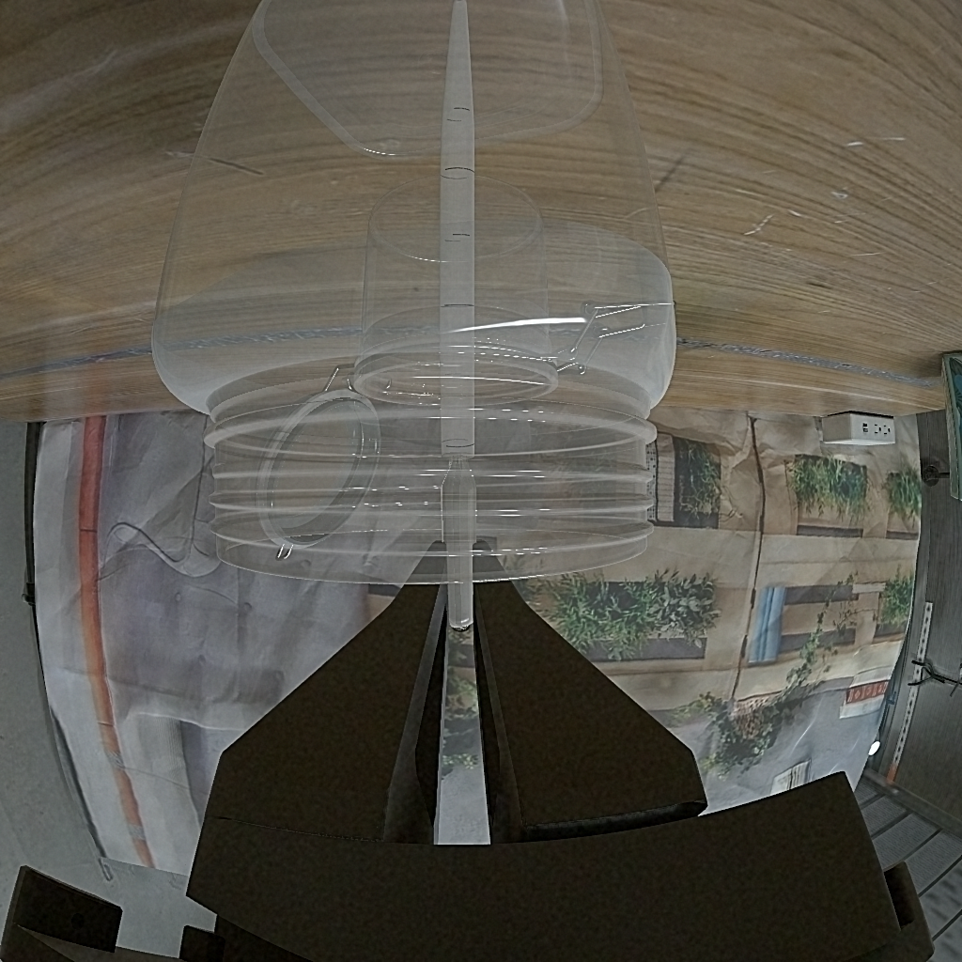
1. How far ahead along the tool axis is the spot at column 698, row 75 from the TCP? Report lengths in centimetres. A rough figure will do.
~5 centimetres
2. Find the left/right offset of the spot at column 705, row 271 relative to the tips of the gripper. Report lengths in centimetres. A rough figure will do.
right 13 centimetres
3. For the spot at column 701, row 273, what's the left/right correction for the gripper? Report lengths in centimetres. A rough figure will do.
right 13 centimetres
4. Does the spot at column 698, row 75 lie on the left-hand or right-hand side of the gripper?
right
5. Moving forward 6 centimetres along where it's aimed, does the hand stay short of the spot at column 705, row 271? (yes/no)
yes
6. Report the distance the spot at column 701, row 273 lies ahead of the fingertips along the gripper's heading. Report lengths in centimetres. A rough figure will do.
~16 centimetres
